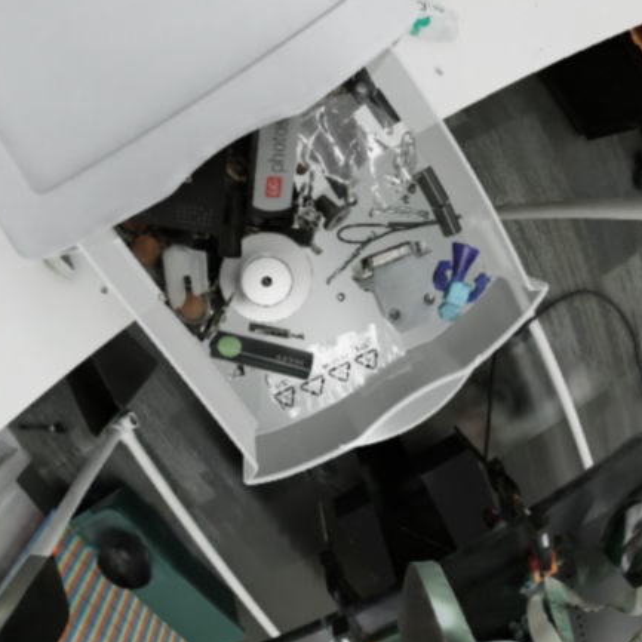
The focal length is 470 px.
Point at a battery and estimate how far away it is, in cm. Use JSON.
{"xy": [237, 355], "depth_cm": 22.4}
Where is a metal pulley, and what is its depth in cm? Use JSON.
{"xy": [257, 276], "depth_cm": 20.7}
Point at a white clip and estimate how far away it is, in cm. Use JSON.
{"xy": [175, 273], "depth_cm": 20.5}
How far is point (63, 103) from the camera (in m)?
0.143
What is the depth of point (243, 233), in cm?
20.6
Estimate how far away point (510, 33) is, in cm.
25.9
